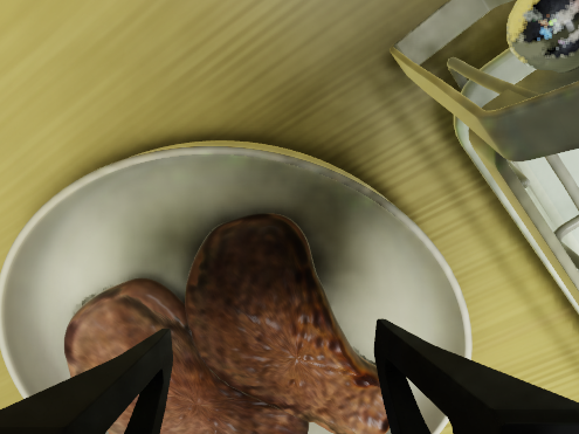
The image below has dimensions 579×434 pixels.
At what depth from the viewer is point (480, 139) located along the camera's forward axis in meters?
0.112

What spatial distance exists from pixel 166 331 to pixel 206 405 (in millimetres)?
104

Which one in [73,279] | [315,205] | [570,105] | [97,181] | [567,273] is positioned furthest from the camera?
[73,279]

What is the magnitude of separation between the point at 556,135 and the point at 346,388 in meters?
0.176

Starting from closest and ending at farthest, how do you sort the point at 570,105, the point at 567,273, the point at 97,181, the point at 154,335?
1. the point at 570,105
2. the point at 567,273
3. the point at 154,335
4. the point at 97,181

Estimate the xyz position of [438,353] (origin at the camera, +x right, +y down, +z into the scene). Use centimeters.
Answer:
(3.8, 3.5, 11.8)

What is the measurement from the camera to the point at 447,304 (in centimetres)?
19.9

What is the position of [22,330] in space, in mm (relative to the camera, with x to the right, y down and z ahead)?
(-127, 54, 211)

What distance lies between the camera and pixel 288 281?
202 mm

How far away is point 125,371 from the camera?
111 millimetres

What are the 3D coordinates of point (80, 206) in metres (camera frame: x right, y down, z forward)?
(-0.090, -0.005, 0.191)

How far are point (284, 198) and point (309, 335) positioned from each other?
0.067 metres

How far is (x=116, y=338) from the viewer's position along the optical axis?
0.218 meters

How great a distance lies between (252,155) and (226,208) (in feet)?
0.161

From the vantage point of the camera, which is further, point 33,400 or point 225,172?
point 225,172

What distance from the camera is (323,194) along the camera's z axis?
195mm

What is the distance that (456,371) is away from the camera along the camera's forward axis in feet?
0.345

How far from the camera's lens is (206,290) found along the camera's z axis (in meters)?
0.203

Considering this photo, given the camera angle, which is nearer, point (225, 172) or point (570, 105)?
point (570, 105)

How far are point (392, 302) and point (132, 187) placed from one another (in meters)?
0.132

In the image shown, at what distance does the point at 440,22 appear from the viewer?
16.5 cm

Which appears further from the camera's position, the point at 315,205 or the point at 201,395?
the point at 201,395

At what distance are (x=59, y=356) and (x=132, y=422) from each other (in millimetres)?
123
